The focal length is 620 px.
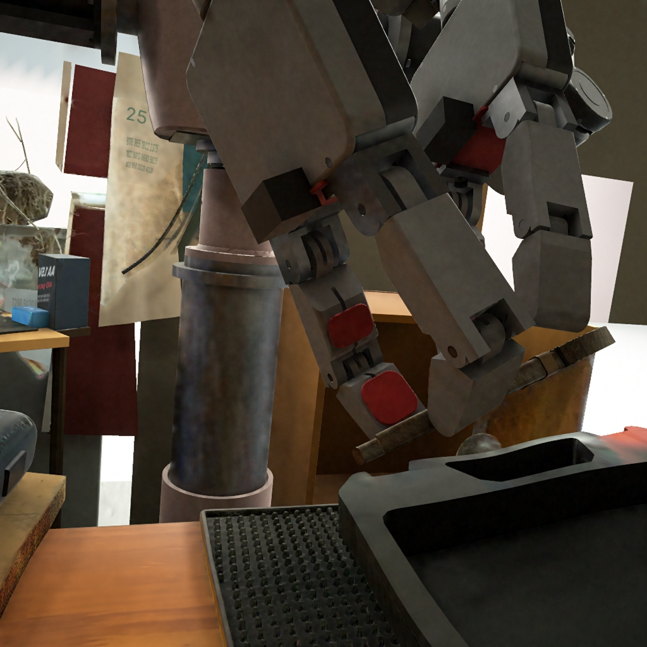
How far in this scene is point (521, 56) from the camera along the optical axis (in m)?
0.378

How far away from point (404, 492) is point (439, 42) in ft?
1.128

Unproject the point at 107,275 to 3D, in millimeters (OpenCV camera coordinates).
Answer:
(-513, -113, 1480)

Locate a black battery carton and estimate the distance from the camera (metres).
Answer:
(69, 302), 1.245 metres

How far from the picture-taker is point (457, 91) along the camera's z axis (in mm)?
448

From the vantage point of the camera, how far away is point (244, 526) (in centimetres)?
46.9

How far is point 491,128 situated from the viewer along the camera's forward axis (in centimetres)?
42.4

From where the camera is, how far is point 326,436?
1627 millimetres

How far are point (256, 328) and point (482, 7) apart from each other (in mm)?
477

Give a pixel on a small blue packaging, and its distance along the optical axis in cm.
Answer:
(42, 316), 122.6 cm

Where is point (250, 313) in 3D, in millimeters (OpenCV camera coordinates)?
(-93, -12, 793)

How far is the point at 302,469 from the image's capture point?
1.292m

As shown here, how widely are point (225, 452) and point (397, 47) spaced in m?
0.558

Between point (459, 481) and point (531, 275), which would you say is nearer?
point (531, 275)

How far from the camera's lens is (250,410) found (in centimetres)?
82.1

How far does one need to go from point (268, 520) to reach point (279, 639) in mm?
140

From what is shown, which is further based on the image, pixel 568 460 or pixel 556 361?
pixel 568 460

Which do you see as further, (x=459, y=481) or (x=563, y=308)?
(x=459, y=481)

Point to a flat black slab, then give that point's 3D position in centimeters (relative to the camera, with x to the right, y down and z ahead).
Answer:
(18, 327), at (-58.5, 0.8, 119.3)

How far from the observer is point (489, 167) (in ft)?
1.519
